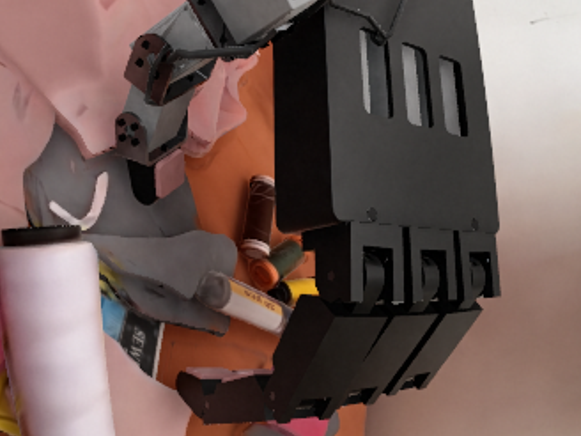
How far away does the large pale pink cloth at 66,59 sit from the point where this was shot? Round it. Reply in plain English. The camera is 29 centimeters from the large pale pink cloth at 66,59.
Depth of the spot at pixel 16,41 from the viewer? Round it. Reply in plain English. Around 27 centimeters.
What's the range from the camera to the large white thread spool at 29,312? Round it. Reply in plain English. About 24 centimeters.
If I'm looking through this camera, how far away is the spot at pixel 61,156? Round it. Reply in plain English. It's about 30 centimeters away.
distance from camera to the spot at pixel 261,404? Round it. Reply in plain English. Close to 27 centimeters.
Who is nearer to the camera, the spot at pixel 339,286 or the spot at pixel 59,114? Reply in plain English. The spot at pixel 339,286, I think.
I want to know how far the large white thread spool at 29,312 is from the large pale pink cloth at 66,59. Round it. Reply in plain English. Best guess: 13 centimeters.
how far is it the spot at pixel 339,286 to the spot at pixel 261,404
Round it. Reply in plain English. It comes to 7 centimeters.
